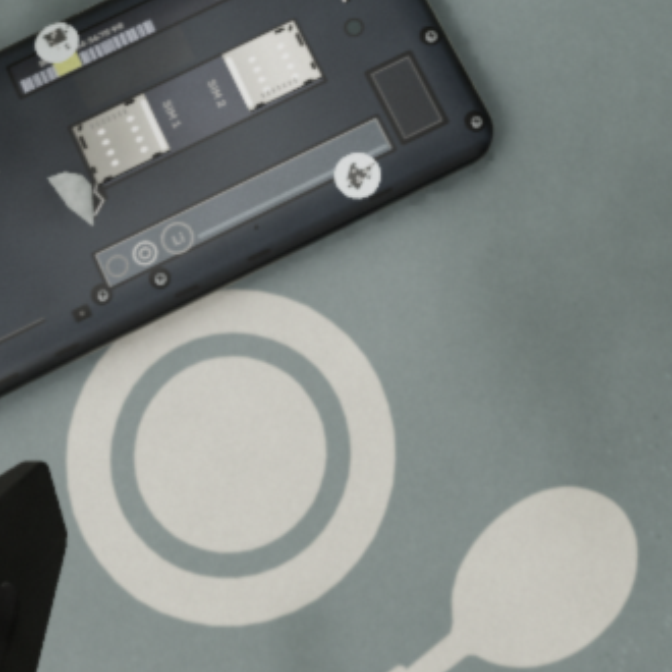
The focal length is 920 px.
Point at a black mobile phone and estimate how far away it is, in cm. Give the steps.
Position in the image: (182, 202)
Endpoints: (64, 18), (199, 299)
Span in pixels = √((199 - 64)² + (299 - 18)²) = 312 px
Real span ≈ 7.4 cm
Depth = focal length × real span / span in pixels = 920 × 7.4 / 312 = 21.8 cm
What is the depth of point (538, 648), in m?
0.197
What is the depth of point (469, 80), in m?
0.211
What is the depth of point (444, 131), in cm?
20.7
